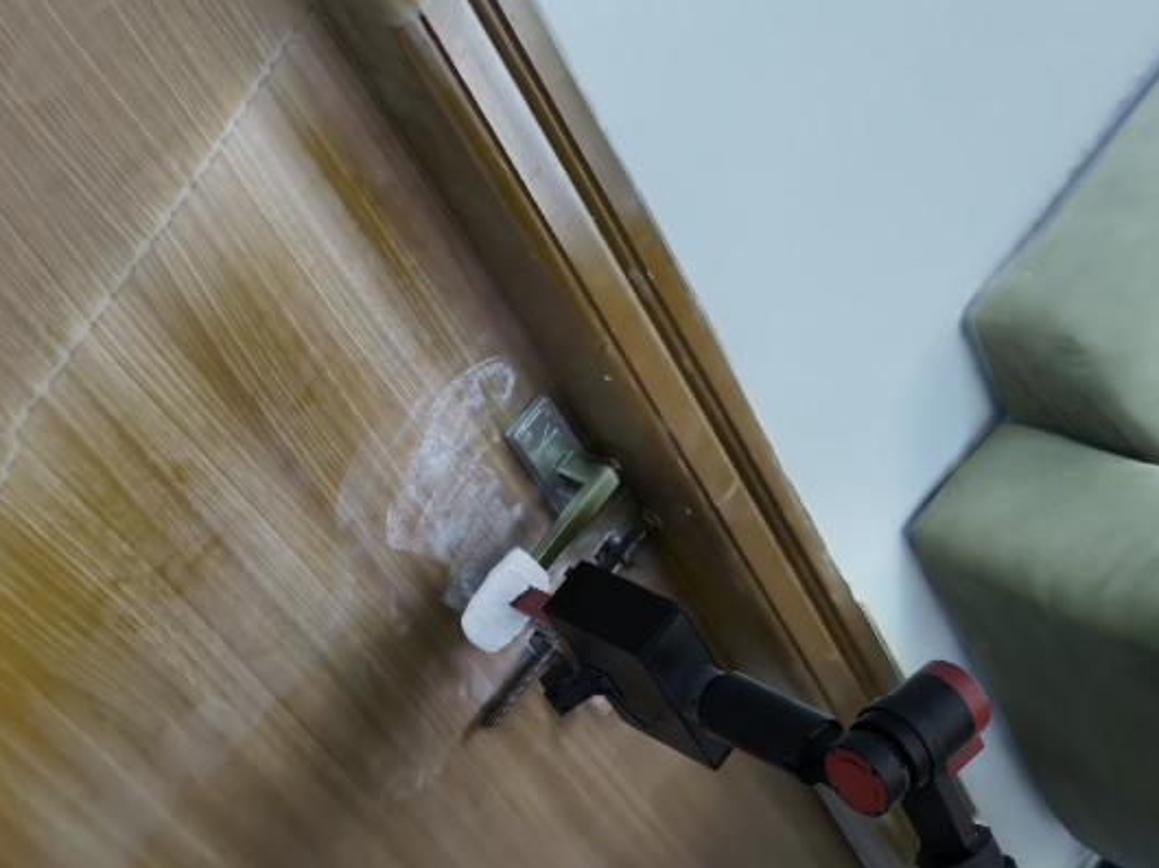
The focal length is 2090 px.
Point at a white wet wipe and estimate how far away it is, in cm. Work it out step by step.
Pixel: (512, 578)
Edge pixels: (476, 644), (533, 562)
Apparent size = √((533 − 476)² + (644 − 562)²) = 100 px
Actual size ≈ 7.0 cm
Distance from the camera = focal length × actual size ÷ apparent size = 2090 × 7.0 ÷ 100 = 146.3 cm
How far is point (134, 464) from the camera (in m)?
1.28
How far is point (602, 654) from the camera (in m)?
1.33
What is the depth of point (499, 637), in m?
1.43
